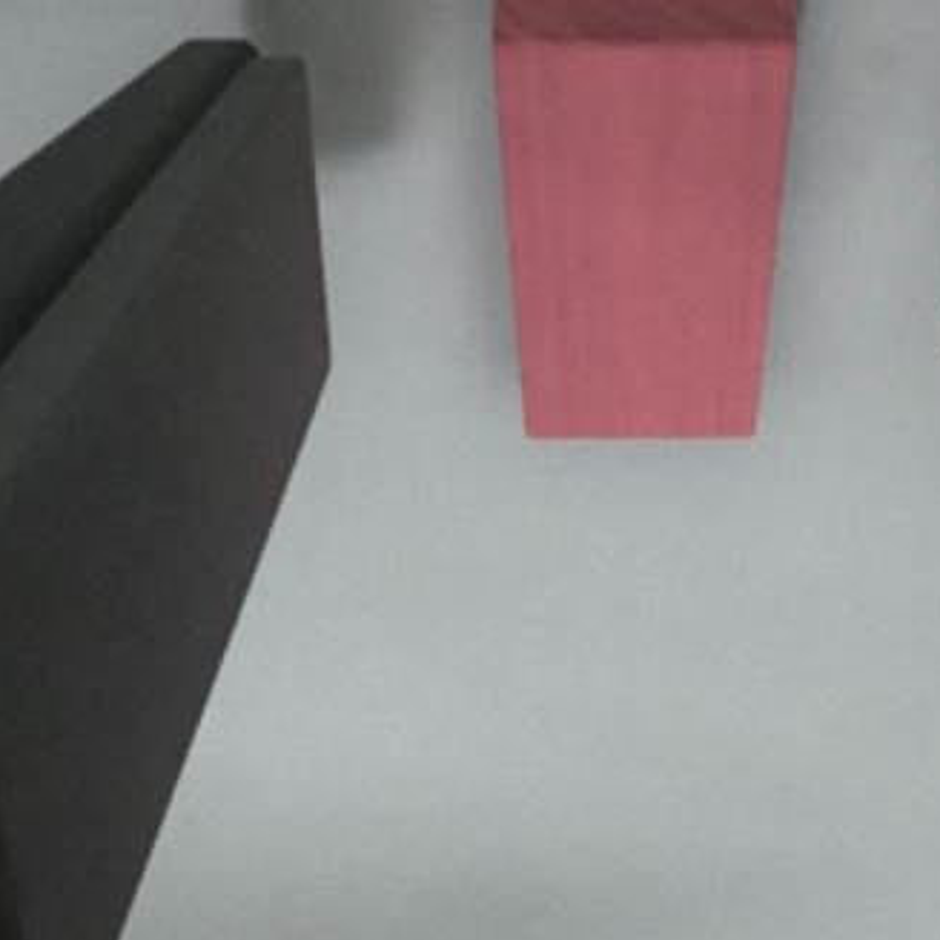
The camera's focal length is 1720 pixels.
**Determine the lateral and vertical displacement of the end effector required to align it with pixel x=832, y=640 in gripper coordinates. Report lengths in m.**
The gripper should go 0.02 meters right and 0.07 meters down.

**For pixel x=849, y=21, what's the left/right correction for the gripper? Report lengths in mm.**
14 millimeters right to line up with pixel x=849, y=21.

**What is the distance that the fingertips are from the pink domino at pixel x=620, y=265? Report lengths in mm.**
Close to 15 millimeters.

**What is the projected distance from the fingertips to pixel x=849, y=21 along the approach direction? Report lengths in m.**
0.01 meters.

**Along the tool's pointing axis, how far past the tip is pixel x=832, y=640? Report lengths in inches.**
2 inches in the pointing direction.

